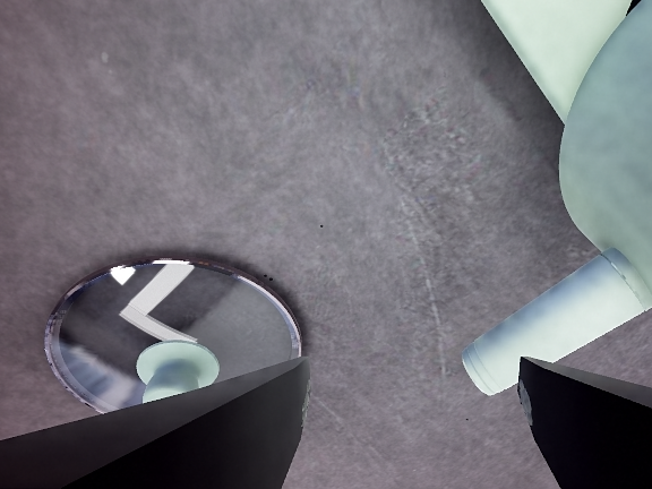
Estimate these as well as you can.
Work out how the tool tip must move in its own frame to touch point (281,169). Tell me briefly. Travel 6.7 cm left, 3.5 cm up and 15.5 cm forward.
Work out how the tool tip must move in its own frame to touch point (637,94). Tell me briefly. Travel 8.6 cm right, 7.1 cm up and 7.4 cm forward.
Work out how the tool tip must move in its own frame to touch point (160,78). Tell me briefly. Travel 11.7 cm left, 8.1 cm up and 13.0 cm forward.
